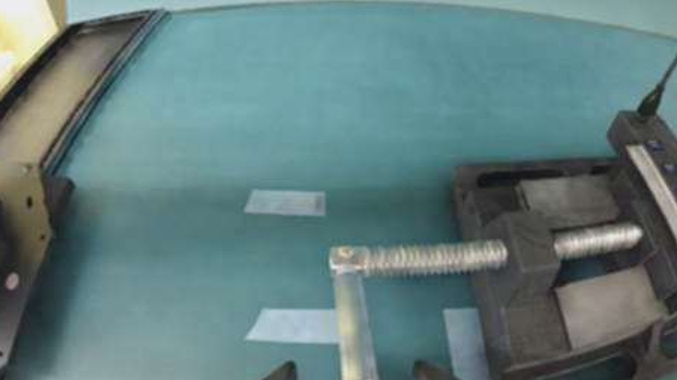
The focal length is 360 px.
[INFO] the black usb plug seen at (650, 105) left or right of hand: Right
[INFO] nearer to end effector the surface at (236, 122) vs the grey drill press vise seen at (580, 323): The grey drill press vise seen at (580, 323)
[INFO] fingertips to the surface at (42, 284) along approach axis: 0.05 m
[INFO] claw alignment to the surface at (228, 45): Left 0.12 m, up 0.14 m
[INFO] L/R of the surface at (42, 284) w.r.t. gripper: Left
[INFO] the black usb plug seen at (650, 105) depth value: 0.17 m
